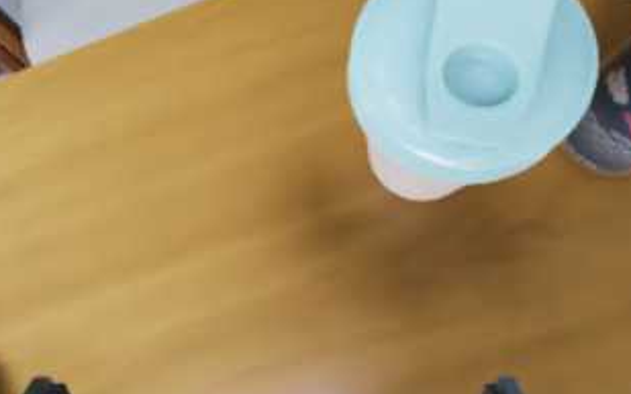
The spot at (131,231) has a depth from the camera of 321 mm.
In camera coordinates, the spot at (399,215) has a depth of 310 mm.
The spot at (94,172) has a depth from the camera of 331 mm.
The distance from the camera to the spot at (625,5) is 324 mm.
